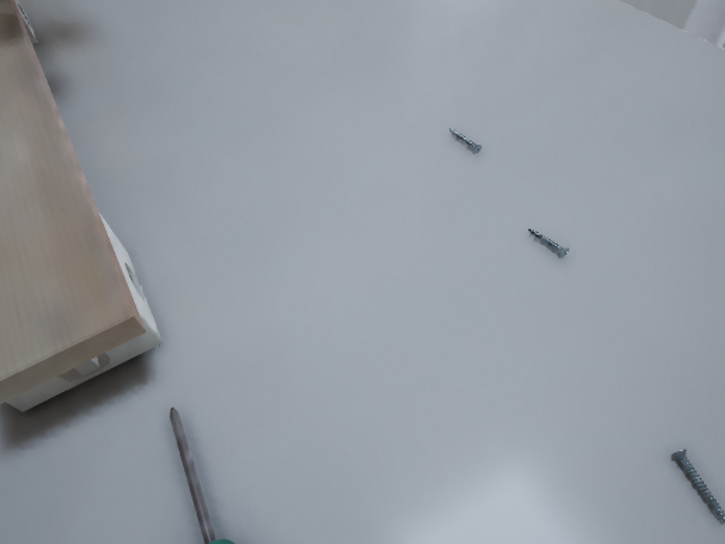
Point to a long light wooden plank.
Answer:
[10, 139]

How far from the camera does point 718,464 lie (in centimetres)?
23.1

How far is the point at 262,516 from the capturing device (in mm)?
224

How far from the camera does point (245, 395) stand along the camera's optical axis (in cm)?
26.2

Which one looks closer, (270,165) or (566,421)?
(566,421)

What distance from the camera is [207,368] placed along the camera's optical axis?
273mm

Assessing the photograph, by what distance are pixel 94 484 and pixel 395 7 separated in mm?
494

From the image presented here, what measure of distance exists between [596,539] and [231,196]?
0.299 m

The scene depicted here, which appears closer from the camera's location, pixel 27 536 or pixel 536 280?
pixel 27 536

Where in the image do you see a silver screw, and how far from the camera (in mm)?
[704,489], 221 mm

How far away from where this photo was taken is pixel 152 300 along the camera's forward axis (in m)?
0.304

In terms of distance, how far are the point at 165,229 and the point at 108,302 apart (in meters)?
0.124

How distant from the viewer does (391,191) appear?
13.86 inches

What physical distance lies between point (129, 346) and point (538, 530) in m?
0.228

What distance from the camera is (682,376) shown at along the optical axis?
0.848ft

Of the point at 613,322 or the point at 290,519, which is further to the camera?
the point at 613,322

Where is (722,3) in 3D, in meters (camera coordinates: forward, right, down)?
(1.333, 0.917, -0.682)

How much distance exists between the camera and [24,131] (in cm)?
31.3

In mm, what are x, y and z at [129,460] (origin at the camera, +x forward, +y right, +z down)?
(242, -119, 96)
